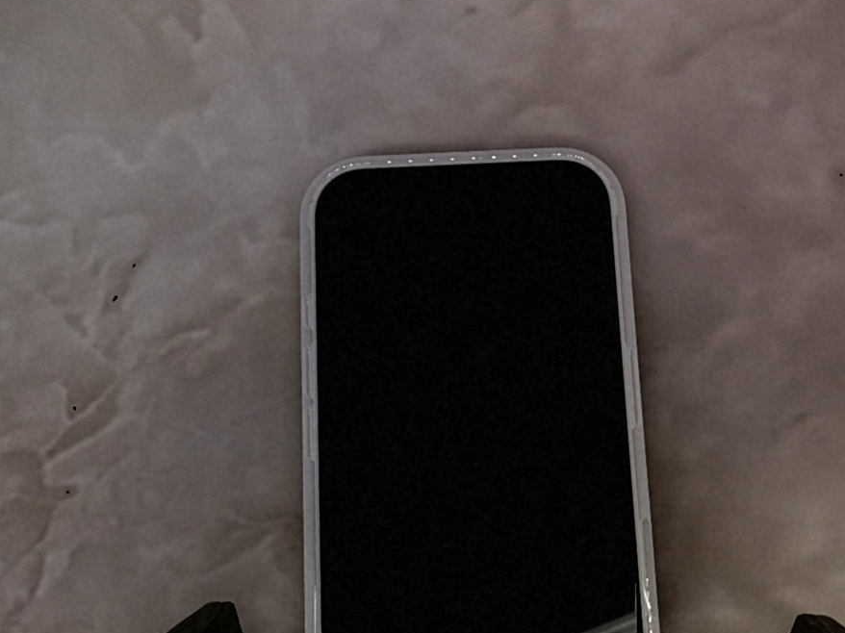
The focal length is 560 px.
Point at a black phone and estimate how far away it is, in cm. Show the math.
Location: (418, 433)
Opposite edges: (317, 446), (629, 441)
Size in pixels = sqrt((629 - 317)^2 + (446 - 441)^2) = 312 px
Real size: about 7.0 cm
Distance from the camera = focal length * real size / size in pixels = 560 * 7.0 / 312 = 12.6 cm
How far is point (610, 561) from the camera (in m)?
0.121
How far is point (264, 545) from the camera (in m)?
0.132
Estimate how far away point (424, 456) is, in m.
0.124
